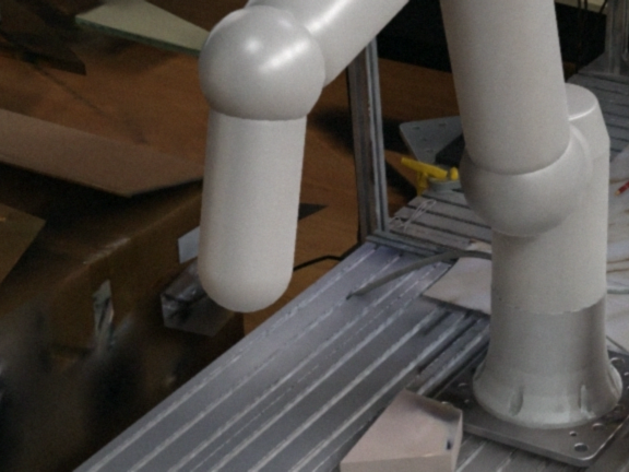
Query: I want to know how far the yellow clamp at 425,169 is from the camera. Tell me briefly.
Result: Approximately 2.90 m.
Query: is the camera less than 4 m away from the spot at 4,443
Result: yes
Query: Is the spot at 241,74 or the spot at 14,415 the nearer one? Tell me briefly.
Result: Should be the spot at 241,74.
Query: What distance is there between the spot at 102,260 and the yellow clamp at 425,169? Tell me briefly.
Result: It's about 0.50 m.
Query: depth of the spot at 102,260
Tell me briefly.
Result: Its depth is about 2.83 m.
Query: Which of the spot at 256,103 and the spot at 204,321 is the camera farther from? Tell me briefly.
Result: The spot at 204,321 sits farther back.
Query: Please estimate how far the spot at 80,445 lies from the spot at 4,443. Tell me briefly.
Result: It comes to 0.17 m.
